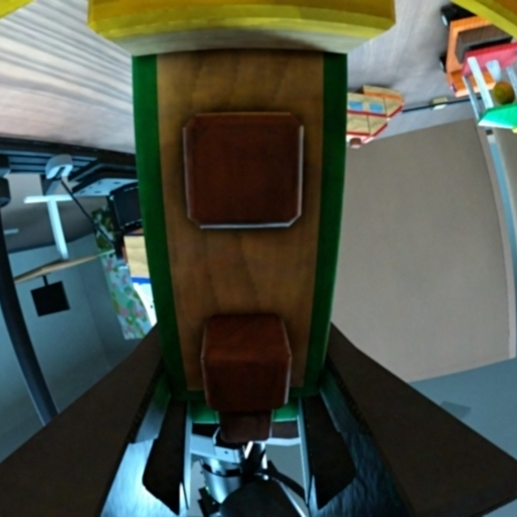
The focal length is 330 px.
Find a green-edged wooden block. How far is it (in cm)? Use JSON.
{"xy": [233, 186], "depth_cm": 3.6}
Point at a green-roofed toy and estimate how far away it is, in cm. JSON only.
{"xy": [494, 54], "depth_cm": 19.1}
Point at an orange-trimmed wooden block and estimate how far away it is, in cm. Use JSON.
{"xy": [392, 95], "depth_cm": 40.5}
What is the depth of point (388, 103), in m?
0.404
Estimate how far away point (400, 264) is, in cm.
87.4
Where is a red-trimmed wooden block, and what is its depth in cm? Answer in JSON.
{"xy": [377, 125], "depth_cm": 40.3}
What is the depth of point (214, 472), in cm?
22.0
